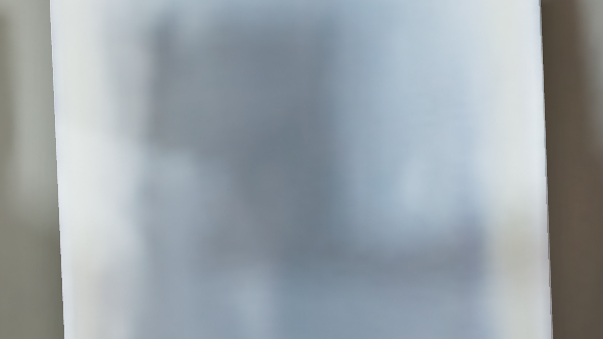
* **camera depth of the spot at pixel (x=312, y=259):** 4.7 inches
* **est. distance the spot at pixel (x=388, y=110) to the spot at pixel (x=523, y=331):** 1.2 inches
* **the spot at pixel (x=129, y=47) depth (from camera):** 4.6 inches
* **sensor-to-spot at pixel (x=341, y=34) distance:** 4.6 inches
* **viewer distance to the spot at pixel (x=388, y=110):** 4.7 inches
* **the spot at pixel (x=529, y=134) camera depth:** 4.7 inches
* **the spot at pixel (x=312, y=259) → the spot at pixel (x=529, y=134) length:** 1.2 inches
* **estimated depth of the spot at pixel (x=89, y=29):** 4.6 inches
